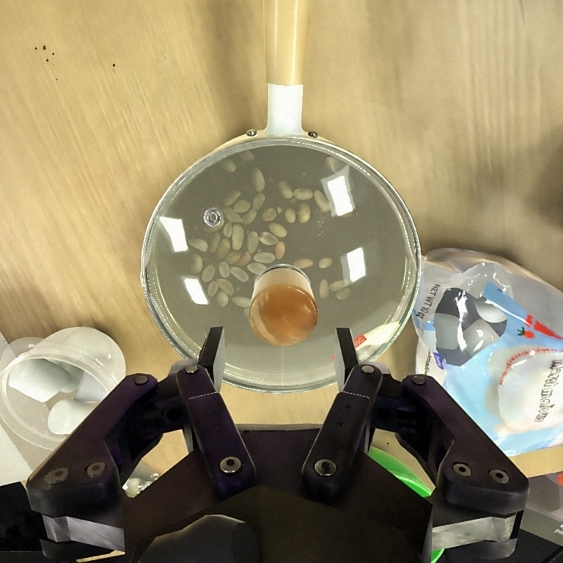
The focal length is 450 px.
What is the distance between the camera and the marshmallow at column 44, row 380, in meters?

Approximately 0.333 m.

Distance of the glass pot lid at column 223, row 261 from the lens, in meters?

Approximately 0.258 m.

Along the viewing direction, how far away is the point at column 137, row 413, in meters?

Approximately 0.168 m.

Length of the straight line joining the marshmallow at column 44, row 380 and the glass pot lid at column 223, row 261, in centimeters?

Approximately 18.0 cm.

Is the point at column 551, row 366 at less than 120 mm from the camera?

No.

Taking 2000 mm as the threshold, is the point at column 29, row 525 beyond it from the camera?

No.

